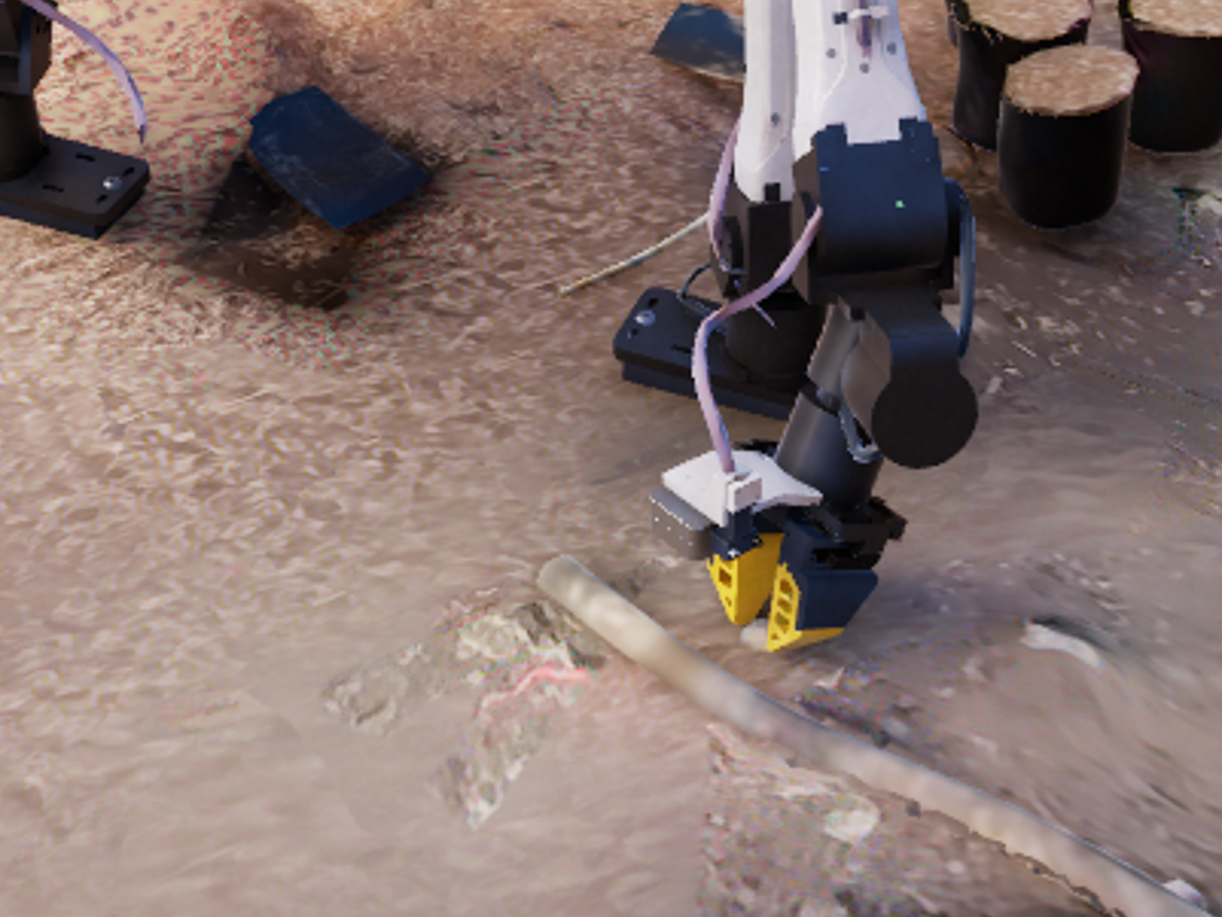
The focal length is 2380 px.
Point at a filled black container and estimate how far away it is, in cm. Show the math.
Pixel: (1074, 132)
Edges: (1048, 229), (1074, 45)
Size in pixels = sqrt((1074 - 1048)^2 + (229 - 45)^2) = 186 px
Real size ≈ 12.8 cm
Depth = focal length * real size / size in pixels = 2380 * 12.8 / 186 = 163.8 cm
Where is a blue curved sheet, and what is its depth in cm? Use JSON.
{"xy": [339, 184], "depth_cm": 164.4}
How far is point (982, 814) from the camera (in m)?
1.220
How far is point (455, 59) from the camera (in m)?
1.769
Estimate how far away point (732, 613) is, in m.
1.347
